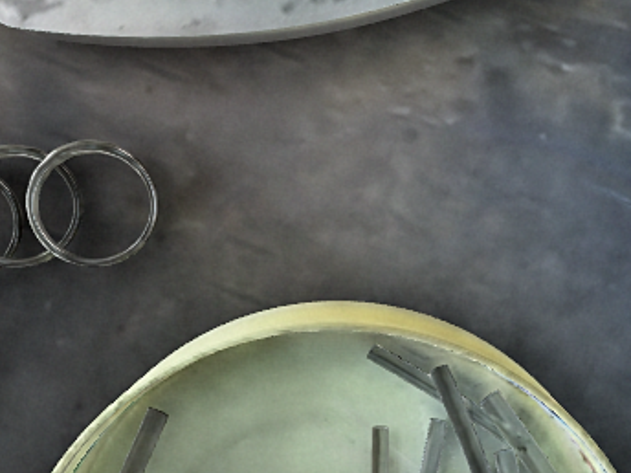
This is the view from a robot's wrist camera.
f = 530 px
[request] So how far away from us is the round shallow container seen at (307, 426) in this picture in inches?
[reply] 4.1 inches.
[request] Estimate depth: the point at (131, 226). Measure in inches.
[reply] 4.0 inches.
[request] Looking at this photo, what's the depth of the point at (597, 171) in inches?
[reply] 3.7 inches.
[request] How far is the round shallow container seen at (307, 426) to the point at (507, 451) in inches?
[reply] 1.5 inches.
